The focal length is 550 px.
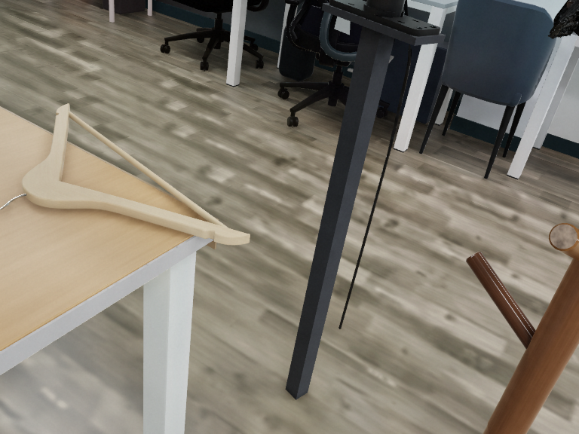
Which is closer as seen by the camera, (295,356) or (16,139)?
(16,139)

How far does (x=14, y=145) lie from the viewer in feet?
2.594

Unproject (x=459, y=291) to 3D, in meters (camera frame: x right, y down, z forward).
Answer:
(0.589, 0.260, 1.898)

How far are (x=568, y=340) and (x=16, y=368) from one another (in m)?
1.328

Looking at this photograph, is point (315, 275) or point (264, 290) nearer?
point (315, 275)

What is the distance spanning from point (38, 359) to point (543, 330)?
4.286 feet

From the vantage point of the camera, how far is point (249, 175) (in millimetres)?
2379

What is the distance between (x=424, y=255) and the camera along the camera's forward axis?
6.755ft

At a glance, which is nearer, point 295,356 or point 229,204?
point 295,356

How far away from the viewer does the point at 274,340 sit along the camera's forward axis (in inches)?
62.13

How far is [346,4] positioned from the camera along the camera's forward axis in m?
0.938

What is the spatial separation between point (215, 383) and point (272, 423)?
18.5cm

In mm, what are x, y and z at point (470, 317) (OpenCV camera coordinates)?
(590, 329, 1790)

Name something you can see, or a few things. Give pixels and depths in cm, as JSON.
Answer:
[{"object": "brown wooden coat rack", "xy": [544, 367], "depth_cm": 45.7}, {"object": "light wooden clothes hanger", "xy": [39, 187], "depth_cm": 68.2}]

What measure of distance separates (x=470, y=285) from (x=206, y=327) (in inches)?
37.63

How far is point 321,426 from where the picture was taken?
1356 mm

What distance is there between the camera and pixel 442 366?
1587mm

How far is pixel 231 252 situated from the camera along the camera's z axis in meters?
1.898
